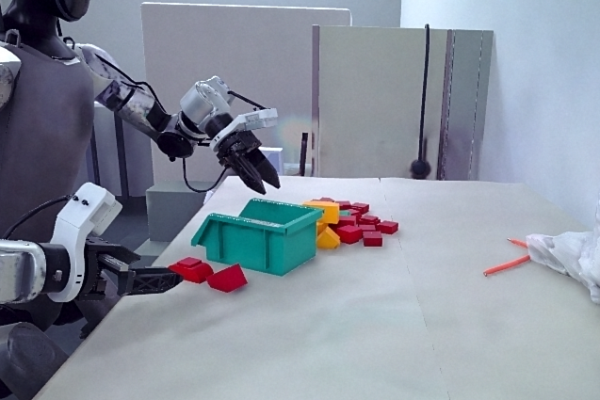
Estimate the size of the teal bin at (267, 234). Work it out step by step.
Real span ~ 17.9 cm
Edges: (203, 221), (316, 245)
Span in pixels = sqrt((316 - 203)**2 + (245 - 221)**2) = 116 px
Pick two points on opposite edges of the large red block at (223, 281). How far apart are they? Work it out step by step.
Real span ~ 4.9 cm
Edges: (210, 287), (242, 273)
Span in pixels = sqrt((242 - 210)**2 + (287 - 273)**2) = 35 px
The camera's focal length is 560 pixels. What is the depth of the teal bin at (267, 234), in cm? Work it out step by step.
Depth = focal length * real span / span in pixels = 560 * 17.9 / 116 = 86.4 cm
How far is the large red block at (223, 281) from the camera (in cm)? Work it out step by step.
Depth = focal length * real span / span in pixels = 560 * 4.9 / 35 = 78.4 cm
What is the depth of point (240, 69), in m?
2.51
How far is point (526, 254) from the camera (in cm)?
95.9
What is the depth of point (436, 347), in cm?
64.5
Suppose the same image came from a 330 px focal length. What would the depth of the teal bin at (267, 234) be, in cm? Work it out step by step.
Depth = focal length * real span / span in pixels = 330 * 17.9 / 116 = 50.9 cm
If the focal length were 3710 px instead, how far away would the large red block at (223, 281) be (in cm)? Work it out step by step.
Depth = focal length * real span / span in pixels = 3710 * 4.9 / 35 = 519.4 cm
